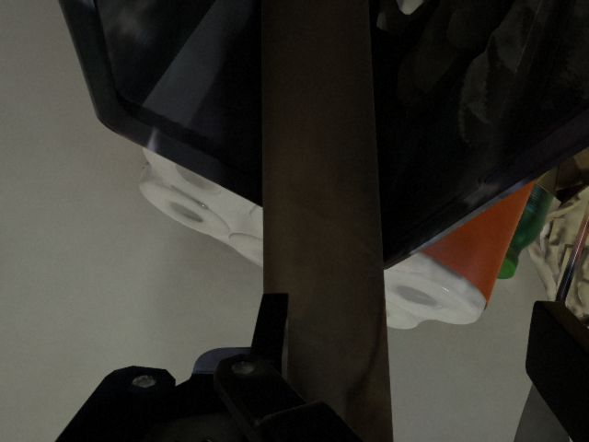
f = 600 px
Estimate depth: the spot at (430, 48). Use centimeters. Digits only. 24.2
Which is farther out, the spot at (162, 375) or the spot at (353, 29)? spot at (353, 29)
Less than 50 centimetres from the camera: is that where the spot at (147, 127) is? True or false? true
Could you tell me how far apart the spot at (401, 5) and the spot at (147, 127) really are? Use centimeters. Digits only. 11.8
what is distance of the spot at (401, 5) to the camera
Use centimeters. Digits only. 22.1
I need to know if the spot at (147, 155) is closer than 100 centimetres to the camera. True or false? true
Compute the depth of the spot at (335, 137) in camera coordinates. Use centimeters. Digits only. 22.5
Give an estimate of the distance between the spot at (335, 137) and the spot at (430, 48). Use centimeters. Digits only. 5.7
